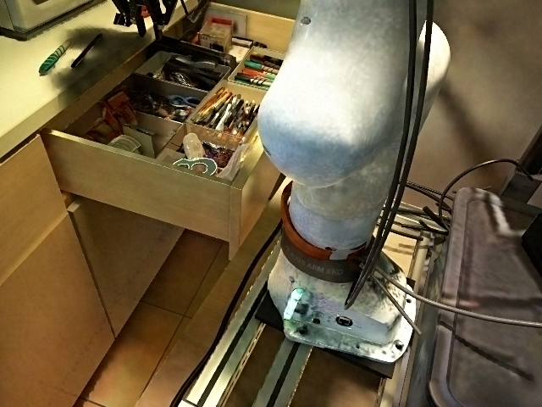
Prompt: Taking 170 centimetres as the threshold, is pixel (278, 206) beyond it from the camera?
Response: nope

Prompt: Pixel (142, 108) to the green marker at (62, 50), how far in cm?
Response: 23.2 centimetres

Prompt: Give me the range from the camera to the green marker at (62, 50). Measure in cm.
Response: 85.0 centimetres

